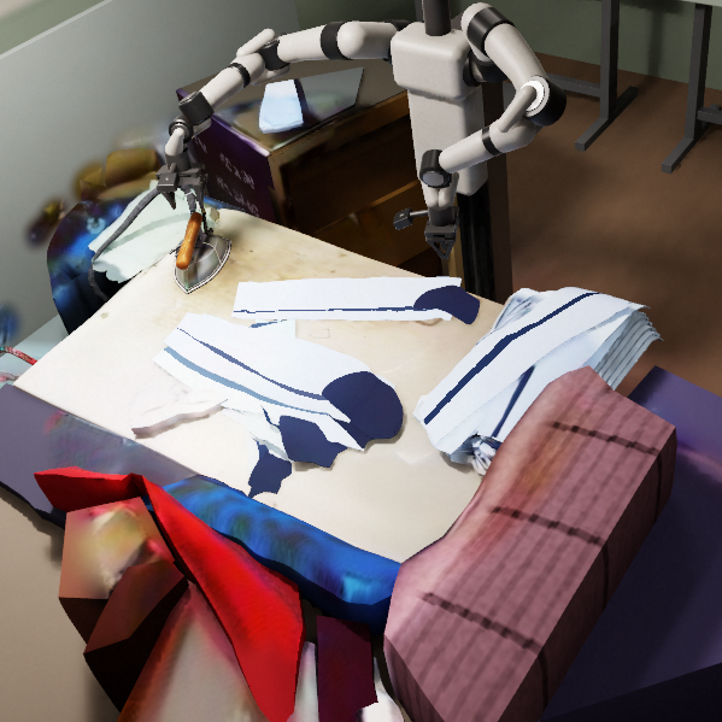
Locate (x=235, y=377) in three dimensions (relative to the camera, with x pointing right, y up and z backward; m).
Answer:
(-0.269, -0.034, -2.178)

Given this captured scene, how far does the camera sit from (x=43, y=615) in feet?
6.213

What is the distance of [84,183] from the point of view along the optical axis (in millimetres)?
2760

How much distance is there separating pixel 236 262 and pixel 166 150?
336 millimetres

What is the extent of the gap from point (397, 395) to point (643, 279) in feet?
5.444

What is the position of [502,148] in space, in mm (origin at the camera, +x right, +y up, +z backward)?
(286, 430, -1988)

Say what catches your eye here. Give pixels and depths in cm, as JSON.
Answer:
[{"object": "iron", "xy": [204, 253], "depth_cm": 245.9}, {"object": "red cloth", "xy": [263, 645], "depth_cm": 164.5}]

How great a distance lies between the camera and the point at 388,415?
2.034 m

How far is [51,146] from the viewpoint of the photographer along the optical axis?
2.706 meters

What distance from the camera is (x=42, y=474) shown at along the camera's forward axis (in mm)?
1915

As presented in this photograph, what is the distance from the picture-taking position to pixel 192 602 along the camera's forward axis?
1.703 meters

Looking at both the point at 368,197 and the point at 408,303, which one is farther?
the point at 368,197

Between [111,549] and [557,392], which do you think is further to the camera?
[557,392]

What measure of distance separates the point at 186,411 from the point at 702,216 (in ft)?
7.598

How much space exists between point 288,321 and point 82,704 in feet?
2.988

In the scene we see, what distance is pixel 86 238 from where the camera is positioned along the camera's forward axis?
8.674 feet

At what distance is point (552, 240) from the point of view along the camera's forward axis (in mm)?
3639
